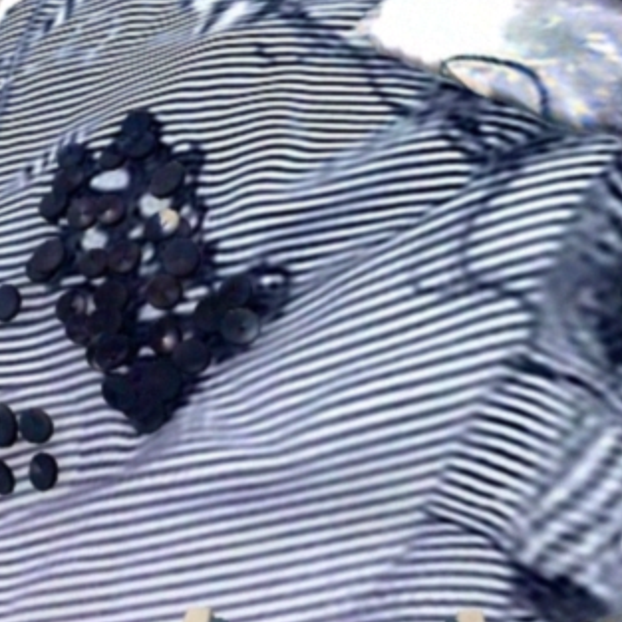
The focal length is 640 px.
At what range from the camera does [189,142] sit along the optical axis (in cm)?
25.7

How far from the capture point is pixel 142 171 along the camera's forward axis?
25.6 cm

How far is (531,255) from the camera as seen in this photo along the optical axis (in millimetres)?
205

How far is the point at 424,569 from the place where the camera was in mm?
200

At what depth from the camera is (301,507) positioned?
0.667ft

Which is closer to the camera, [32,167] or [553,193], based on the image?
[553,193]

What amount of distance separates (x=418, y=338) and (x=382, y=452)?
38 mm

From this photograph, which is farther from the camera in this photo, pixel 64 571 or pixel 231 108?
pixel 231 108

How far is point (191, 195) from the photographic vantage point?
0.251m

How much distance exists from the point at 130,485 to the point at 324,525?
69 millimetres

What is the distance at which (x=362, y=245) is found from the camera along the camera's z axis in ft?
0.765

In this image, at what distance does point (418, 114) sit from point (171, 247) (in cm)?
11.0

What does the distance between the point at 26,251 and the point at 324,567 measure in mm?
180

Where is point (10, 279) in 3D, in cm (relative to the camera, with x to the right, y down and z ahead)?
(-13.0, -1.7, 25.8)

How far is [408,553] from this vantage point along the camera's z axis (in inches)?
7.94

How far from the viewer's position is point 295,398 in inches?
8.22

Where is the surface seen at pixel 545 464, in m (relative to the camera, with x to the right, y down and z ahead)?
(0.079, 0.050, 0.201)

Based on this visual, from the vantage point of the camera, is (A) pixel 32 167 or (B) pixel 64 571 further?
(A) pixel 32 167

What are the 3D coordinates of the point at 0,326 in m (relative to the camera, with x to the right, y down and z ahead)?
(-0.132, 0.004, 0.252)

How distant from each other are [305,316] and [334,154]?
6.7 centimetres

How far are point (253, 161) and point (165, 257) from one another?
49 mm
